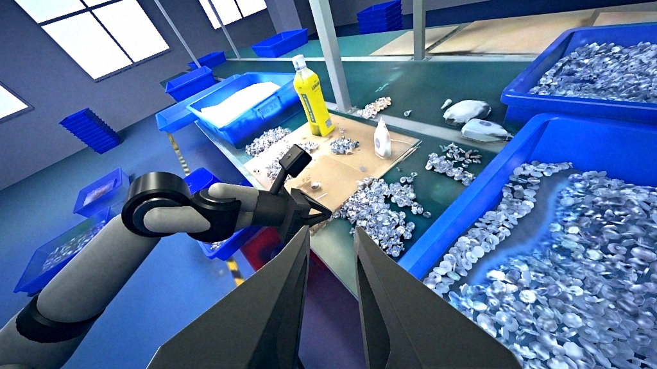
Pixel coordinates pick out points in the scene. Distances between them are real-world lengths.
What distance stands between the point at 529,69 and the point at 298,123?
66.6cm

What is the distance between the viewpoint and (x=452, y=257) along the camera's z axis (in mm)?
267

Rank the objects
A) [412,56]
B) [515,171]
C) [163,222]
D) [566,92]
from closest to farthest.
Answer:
[163,222] → [515,171] → [566,92] → [412,56]

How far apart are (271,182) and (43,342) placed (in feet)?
1.383

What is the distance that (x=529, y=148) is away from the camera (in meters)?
0.352

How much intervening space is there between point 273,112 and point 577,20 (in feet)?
3.710

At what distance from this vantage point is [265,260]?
929 mm

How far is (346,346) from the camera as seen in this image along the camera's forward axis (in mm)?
903

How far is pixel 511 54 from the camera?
0.703 metres

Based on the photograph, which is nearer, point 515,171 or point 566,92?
point 515,171

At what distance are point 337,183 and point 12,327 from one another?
46.7cm

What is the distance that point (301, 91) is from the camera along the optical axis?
1.938 ft

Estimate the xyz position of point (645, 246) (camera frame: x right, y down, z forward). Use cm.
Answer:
(35.4, 6.9, 23.6)

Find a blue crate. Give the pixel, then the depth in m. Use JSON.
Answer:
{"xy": [246, 93], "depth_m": 1.226}

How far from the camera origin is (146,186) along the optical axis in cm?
23.1

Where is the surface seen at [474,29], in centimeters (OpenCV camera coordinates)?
(65.6, -69.7, 95.1)

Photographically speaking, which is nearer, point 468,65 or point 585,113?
point 585,113

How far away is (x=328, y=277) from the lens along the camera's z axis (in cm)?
113.6
